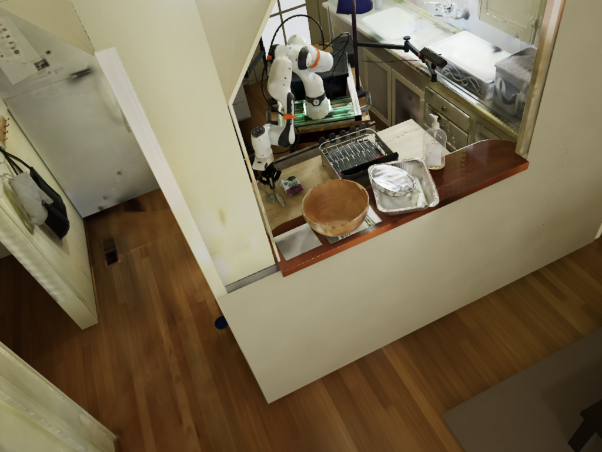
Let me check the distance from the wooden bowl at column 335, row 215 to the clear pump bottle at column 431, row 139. The direct distance between the wooden bowl at column 335, row 215 and the clear pump bottle at column 431, row 139 works out to 0.54 m.
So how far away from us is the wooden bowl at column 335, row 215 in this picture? Relative to the camera, the wooden bowl at column 335, row 215 sits at a depth of 2.04 m.
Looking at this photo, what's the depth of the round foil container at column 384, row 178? Measured from the camera, the round foil container at column 384, row 178 is 2.05 m away.
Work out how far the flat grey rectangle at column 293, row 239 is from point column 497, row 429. From the flat grey rectangle at column 293, row 239 to point column 497, row 429 it is 1.45 m.
